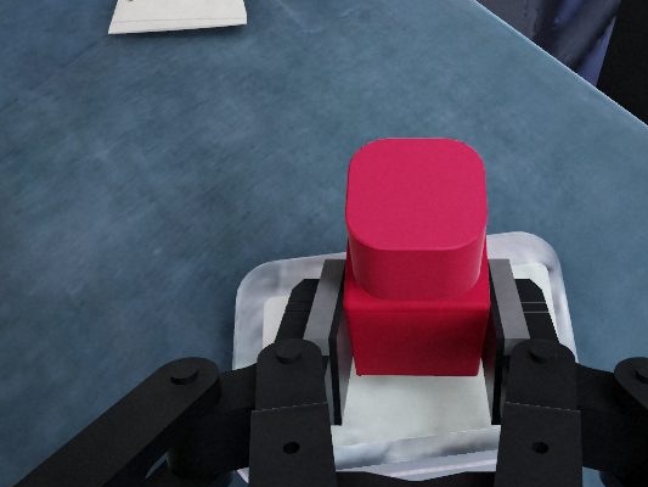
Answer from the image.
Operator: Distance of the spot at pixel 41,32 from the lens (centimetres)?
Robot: 32.4 centimeters
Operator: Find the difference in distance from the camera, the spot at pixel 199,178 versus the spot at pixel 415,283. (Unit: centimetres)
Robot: 12.9 centimeters
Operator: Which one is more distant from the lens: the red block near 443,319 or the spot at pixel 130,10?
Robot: the spot at pixel 130,10
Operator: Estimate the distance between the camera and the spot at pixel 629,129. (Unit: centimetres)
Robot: 26.1 centimeters
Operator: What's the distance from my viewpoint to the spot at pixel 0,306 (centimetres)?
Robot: 24.9 centimeters
